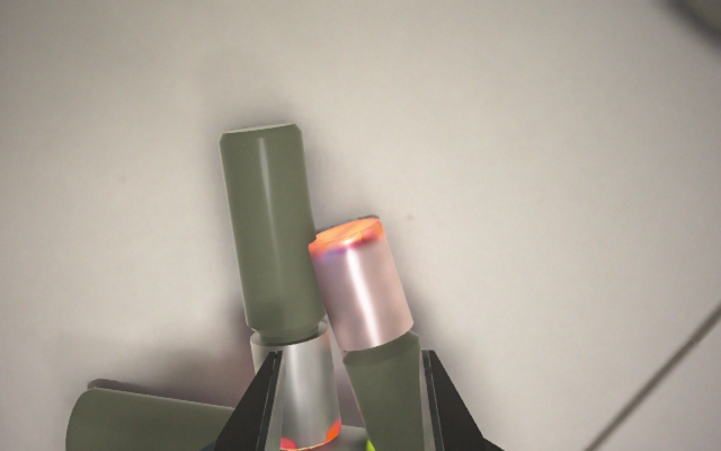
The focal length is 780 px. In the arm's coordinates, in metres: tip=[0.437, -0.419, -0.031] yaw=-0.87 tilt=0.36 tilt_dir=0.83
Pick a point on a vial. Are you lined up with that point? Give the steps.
Vial: at (281, 184)
Going straight down, the gripper lands at: (360, 308)
Error right in the image ~ -0.017 m
Error up in the image ~ 0.029 m
Image right, in the arm's axes = (cos(yaw), sin(yaw)) = (cos(-0.87), sin(-0.87)) = (0.645, -0.764)
Image up, in the arm's axes = (-sin(yaw), cos(yaw)) = (0.764, 0.645)
Move = error right * image right + error up * image up = -0.017 * (0.645, -0.764) + 0.029 * (0.764, 0.645) = (0.011, 0.032) m
Goal = tip + move = (0.437, -0.419) + (0.011, 0.032) = (0.448, -0.387) m
Length of the move = sqrt(0.011**2 + 0.032**2) = 0.034 m
Lined up (within 0.02 m)? 0.034 >= 0.02, so no
